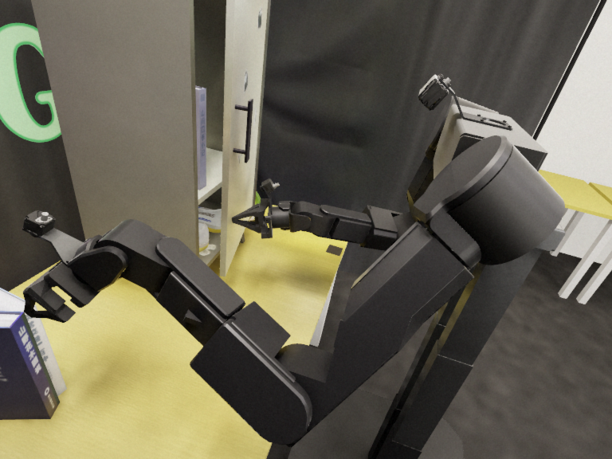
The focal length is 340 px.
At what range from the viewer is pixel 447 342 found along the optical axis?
687mm

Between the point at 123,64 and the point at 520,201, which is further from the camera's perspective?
the point at 123,64

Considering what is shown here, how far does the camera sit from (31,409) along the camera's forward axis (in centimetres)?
69.2

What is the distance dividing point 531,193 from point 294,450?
46.21 inches

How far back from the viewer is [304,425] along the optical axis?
0.416 meters

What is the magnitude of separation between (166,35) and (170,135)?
0.186m

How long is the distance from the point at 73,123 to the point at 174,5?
0.364 m

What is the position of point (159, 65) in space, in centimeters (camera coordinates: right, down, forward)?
(-27.6, -31.2, 67.2)

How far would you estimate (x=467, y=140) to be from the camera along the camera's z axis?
1.456ft

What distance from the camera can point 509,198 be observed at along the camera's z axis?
344 millimetres

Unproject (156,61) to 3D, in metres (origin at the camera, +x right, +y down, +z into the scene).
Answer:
(-0.281, -0.319, 0.670)

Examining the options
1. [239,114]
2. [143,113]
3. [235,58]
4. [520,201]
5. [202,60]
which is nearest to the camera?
[520,201]

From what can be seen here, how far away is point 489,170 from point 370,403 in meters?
1.259

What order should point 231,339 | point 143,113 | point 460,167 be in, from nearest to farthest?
point 460,167 < point 231,339 < point 143,113

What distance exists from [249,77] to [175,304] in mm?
586

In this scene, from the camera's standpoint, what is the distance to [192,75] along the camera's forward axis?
0.670 m

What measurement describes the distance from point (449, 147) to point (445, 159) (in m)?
0.024

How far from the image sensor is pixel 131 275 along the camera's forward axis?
49.9cm

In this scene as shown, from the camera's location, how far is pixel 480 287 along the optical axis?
23.86 inches

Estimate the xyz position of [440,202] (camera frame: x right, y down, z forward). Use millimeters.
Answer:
(151, -30, 374)

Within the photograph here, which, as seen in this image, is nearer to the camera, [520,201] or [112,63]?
[520,201]

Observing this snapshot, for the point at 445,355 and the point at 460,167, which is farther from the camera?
the point at 445,355

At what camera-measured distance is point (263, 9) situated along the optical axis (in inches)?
34.08
